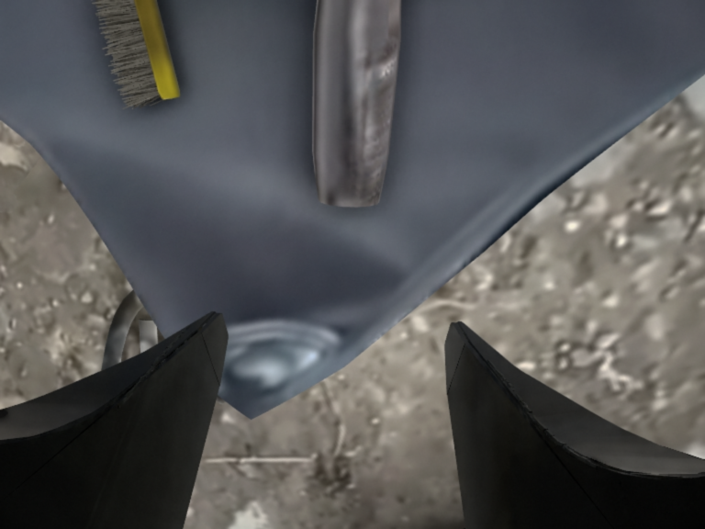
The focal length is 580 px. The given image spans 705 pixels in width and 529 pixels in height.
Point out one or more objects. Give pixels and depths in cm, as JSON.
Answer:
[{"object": "small yellow brush", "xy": [134, 50], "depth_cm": 20.9}]

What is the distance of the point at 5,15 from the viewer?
0.22m

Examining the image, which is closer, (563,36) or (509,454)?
(509,454)

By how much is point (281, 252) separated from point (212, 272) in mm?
29

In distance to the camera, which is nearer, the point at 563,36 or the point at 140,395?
the point at 140,395

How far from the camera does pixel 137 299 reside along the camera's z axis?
48.1 centimetres

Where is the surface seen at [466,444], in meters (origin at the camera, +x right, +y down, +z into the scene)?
(0.025, 0.039, 0.125)

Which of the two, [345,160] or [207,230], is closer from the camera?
[345,160]

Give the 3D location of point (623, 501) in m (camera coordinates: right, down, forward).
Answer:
(0.028, 0.024, 0.059)

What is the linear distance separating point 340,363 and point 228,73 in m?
0.12

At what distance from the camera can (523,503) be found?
0.09 m

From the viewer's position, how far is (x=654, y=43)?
0.606 feet

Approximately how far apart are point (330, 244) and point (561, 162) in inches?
3.48

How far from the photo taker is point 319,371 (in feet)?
0.75

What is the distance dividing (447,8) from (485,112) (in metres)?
0.04

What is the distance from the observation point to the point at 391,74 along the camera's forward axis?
0.19 meters

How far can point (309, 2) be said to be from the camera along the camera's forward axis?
21.3 centimetres

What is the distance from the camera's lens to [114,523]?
0.09 meters
